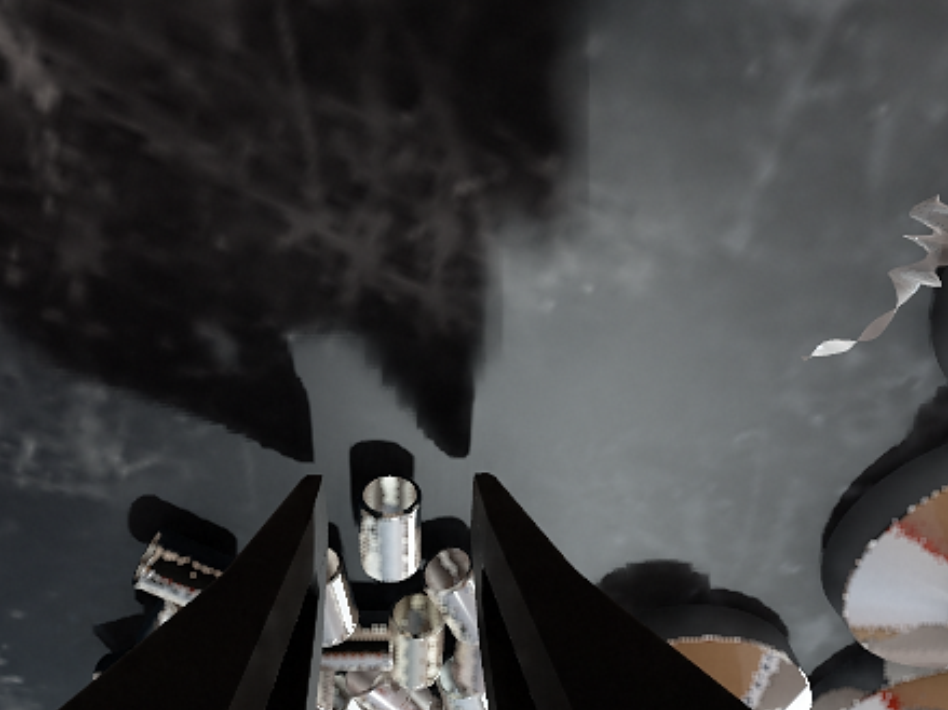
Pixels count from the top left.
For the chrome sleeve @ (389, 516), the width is 0.011 m.
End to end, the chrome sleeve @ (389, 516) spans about 0.019 m.
